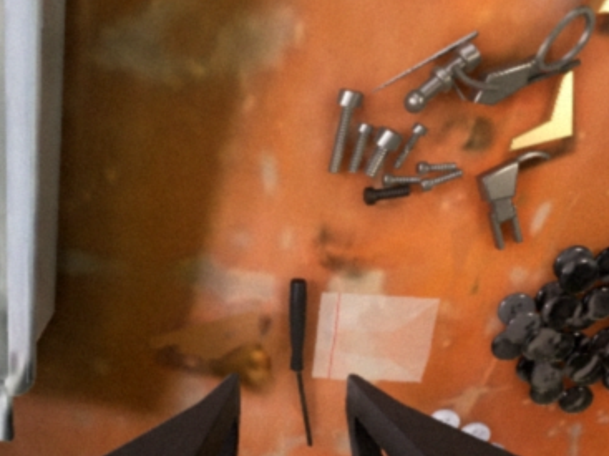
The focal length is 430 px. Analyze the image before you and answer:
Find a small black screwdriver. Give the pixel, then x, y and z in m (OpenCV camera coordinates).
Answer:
[297, 309], at (-0.004, 0.035, 0.173)

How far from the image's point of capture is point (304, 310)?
17.5cm

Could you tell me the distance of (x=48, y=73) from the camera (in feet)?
0.449

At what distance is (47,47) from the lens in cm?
13.3

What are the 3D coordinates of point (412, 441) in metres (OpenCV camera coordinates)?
(0.020, 0.042, 0.080)

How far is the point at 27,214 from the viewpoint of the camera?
11.7 cm

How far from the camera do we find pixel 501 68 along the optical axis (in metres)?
0.157

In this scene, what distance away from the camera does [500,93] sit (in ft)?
0.519

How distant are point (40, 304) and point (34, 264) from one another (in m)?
0.039

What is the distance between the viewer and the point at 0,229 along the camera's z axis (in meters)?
0.159

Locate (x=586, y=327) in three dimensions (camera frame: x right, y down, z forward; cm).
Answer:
(12.0, 4.5, 19.1)

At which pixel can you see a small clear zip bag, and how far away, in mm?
(360, 337), 179 mm

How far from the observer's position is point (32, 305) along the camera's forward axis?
125mm
